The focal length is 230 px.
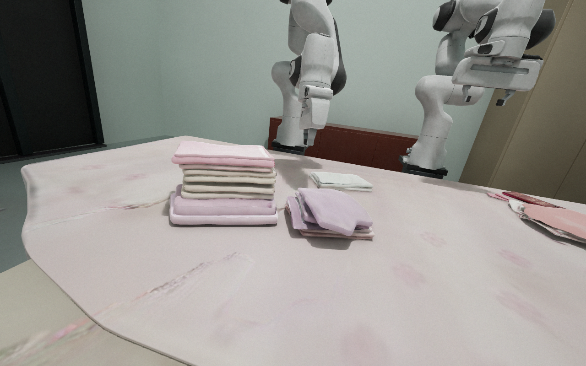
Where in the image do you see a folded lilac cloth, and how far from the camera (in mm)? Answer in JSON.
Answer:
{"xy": [306, 206], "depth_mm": 454}

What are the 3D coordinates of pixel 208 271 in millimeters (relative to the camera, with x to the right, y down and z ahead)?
(-122, 127, 329)

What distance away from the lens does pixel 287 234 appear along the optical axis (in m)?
0.440

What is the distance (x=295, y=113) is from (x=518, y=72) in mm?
777

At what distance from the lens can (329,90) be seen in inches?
22.56

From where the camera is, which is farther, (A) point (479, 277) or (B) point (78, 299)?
(A) point (479, 277)

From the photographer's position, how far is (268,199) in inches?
18.86

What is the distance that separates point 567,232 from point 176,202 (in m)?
0.876

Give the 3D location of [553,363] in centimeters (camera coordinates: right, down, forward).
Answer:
(29.4, 20.5, 25.8)

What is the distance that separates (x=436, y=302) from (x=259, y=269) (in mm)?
256

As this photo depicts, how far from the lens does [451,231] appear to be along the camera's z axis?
0.528 metres

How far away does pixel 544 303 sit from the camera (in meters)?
0.347

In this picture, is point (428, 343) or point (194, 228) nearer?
point (428, 343)

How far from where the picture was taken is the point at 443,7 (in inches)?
37.63

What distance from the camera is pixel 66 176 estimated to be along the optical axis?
57.9 centimetres

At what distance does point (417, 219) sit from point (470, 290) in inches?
8.94

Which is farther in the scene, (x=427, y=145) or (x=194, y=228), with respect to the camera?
(x=427, y=145)

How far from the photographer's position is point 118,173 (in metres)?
0.625
